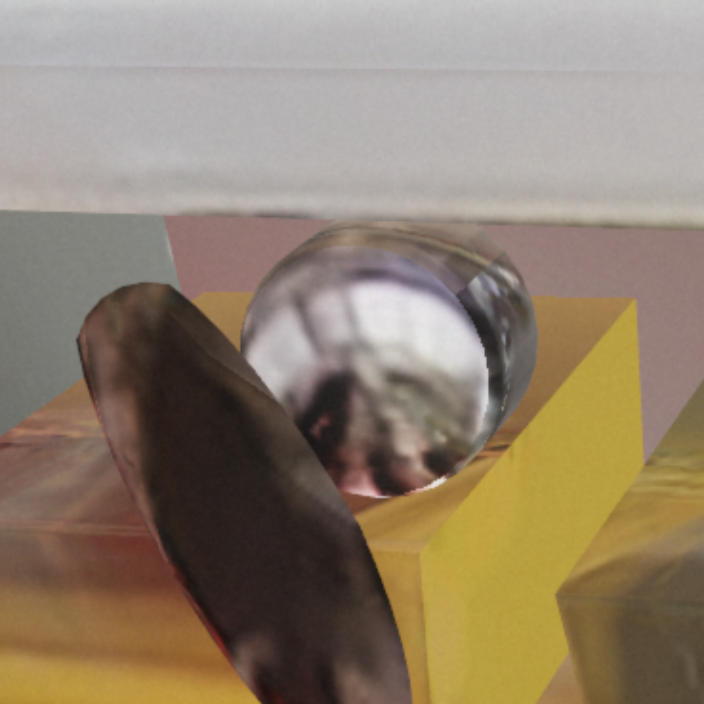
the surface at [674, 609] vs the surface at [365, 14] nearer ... the surface at [365, 14]
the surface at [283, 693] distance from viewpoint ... 17.4 centimetres
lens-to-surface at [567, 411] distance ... 31.7 centimetres
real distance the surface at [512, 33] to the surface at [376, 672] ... 4.5 centimetres
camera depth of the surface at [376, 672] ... 17.2 centimetres
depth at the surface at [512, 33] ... 17.9 centimetres
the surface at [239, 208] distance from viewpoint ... 19.2 centimetres
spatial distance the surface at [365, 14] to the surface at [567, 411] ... 14.0 centimetres
